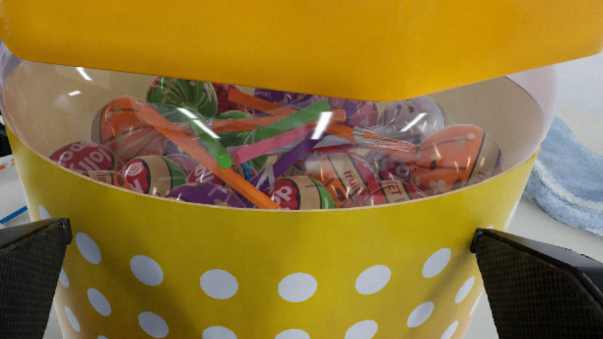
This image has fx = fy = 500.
Tell me the sideways offset of pixel (563, 205) relative to the end effector.
Options: left: 28 centimeters | right: 28 centimeters
-> right: 28 centimeters
Tell me the sideways offset of pixel (578, 29) relative to the end effector.
Options: right: 5 centimeters | left: 5 centimeters
-> right: 5 centimeters
Would the hand remain short of pixel (563, 205) following a 10 centimeters forward move along its axis?
Options: No | Yes
-> Yes
